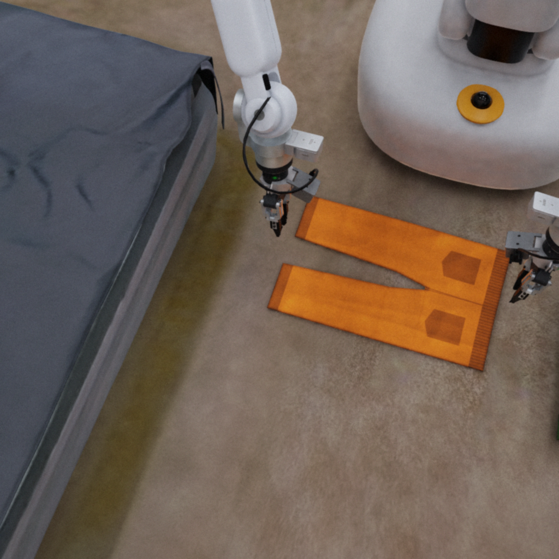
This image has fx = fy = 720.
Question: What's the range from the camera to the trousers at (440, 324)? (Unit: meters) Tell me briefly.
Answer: About 1.56 meters from the camera.

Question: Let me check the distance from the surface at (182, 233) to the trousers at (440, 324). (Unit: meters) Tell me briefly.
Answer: Around 0.62 meters, point to point.

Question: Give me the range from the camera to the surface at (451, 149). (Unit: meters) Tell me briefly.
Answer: Looks like 1.52 meters.

